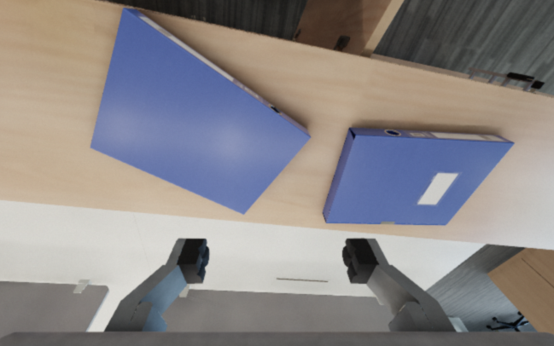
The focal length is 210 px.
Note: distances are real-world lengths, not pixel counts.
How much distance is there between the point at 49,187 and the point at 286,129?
0.539m

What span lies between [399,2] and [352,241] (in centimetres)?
39.0

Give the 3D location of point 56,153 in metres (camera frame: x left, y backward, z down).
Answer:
(0.441, -0.397, -0.038)

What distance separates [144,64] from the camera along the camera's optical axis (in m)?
0.291

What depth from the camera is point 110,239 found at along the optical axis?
77.4 centimetres

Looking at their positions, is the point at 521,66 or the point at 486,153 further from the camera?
the point at 521,66

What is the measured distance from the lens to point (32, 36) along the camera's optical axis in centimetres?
29.1

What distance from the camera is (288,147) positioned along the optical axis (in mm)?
386

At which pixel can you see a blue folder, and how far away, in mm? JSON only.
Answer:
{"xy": [359, 195], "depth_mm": 467}

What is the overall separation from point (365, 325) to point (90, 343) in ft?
4.257

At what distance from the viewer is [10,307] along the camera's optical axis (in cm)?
79.0

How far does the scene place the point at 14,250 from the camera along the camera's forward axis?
0.775m

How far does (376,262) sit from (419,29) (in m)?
1.434

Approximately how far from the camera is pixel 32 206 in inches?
25.74

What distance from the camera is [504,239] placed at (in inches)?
26.46

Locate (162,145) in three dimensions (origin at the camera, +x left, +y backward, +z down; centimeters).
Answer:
(20.5, -36.2, -4.9)

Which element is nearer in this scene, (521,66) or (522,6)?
(522,6)

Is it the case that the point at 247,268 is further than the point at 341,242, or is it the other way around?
the point at 247,268
